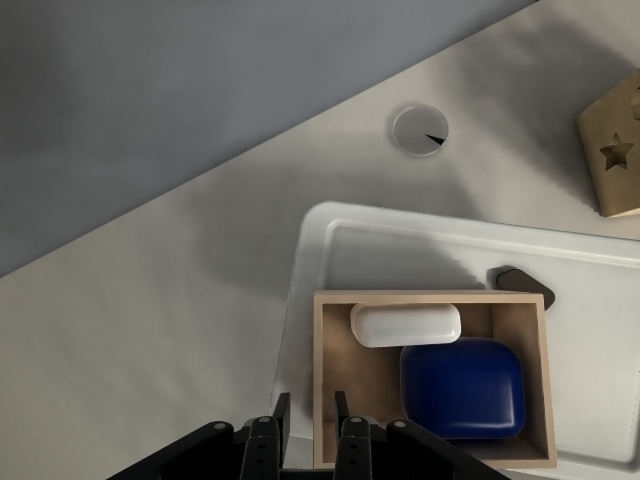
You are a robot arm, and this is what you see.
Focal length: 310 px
Input: Assess if pixel (259, 472) is at a larger distance from the camera than the transparent disc at (419, 121). True or false?
Output: false
Input: Quick one: depth of pixel (96, 93)? Use cm. Digits only.
Output: 26.5
Input: Is pixel (558, 194) or is pixel (536, 365) the farther one from the camera?
Output: pixel (558, 194)
Input: What's the depth of pixel (280, 127) in this frame? Use cm. Digits only.
Output: 43.5
Input: camera to pixel (249, 57) longer than camera to pixel (202, 308)? True or false?
Output: false
Input: Roughly how far is pixel (202, 308) from the transparent disc at (419, 121) in the actual scene? Use cm. Digits only.
Output: 38.8
